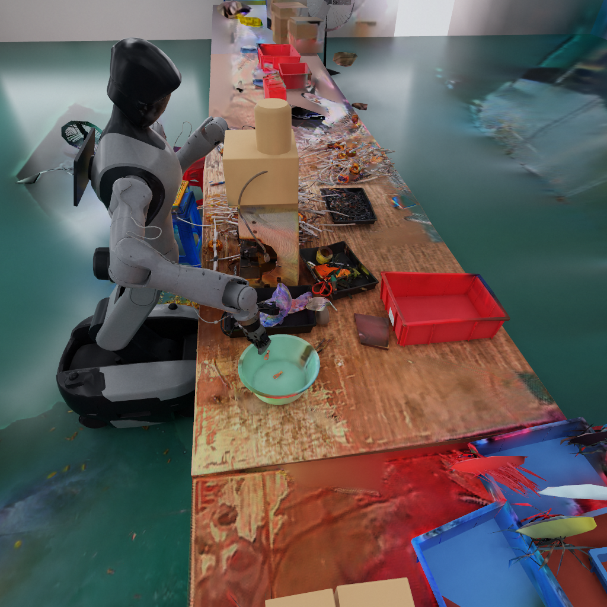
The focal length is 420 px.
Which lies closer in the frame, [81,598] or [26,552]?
[81,598]

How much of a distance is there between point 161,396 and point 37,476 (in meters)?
0.689

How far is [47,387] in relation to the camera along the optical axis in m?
2.288

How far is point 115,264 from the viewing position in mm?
1096

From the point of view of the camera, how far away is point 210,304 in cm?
120.6

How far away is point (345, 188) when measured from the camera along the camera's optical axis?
2437mm

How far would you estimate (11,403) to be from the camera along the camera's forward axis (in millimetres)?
2206

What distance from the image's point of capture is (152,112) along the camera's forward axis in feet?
4.320

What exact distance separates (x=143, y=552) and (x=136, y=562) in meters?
0.042

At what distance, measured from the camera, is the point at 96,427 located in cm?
208.1

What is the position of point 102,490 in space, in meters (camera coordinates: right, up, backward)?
(-0.907, -0.846, -1.898)

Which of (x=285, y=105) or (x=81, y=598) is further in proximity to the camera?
(x=81, y=598)

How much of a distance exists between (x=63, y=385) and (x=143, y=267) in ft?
3.738

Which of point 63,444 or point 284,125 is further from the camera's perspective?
point 63,444

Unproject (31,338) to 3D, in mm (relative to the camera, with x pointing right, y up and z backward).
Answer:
(-1652, -210, -2546)

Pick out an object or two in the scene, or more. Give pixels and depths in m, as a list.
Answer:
- tan machine (249, 162): 1.424 m
- red crate (414, 303): 1.794 m
- pale green basin (298, 354): 1.519 m
- black tray (366, 281): 1.900 m
- dark brown board (373, 334): 1.642 m

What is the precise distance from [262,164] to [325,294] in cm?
61.7

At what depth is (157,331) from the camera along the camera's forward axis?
2.225 m
